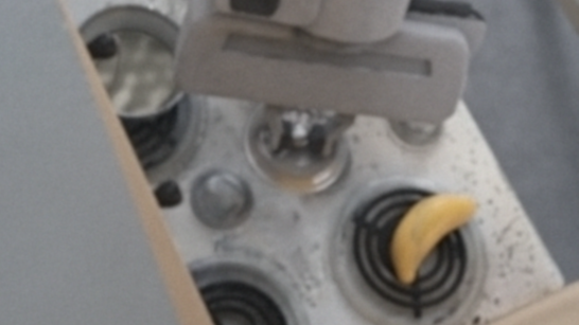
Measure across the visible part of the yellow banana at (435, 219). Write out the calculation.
Physical span ~ 7.4 cm
Edge pixels: (394, 263), (459, 195)
Span in pixels = sqrt((459 - 394)**2 + (263 - 195)**2) = 94 px
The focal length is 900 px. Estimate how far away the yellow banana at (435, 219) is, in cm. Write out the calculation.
Depth = focal length * physical span / span in pixels = 900 * 7.4 / 94 = 70.9 cm
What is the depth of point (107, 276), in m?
0.450
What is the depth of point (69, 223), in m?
0.456
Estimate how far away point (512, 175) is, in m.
1.569
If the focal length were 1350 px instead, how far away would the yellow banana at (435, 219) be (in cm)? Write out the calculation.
Depth = focal length * physical span / span in pixels = 1350 * 7.4 / 94 = 106.3 cm
